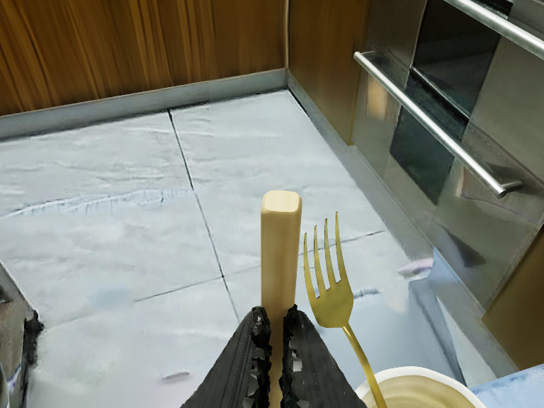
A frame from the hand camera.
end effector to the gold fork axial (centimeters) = 10.2
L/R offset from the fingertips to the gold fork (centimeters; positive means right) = 3.2
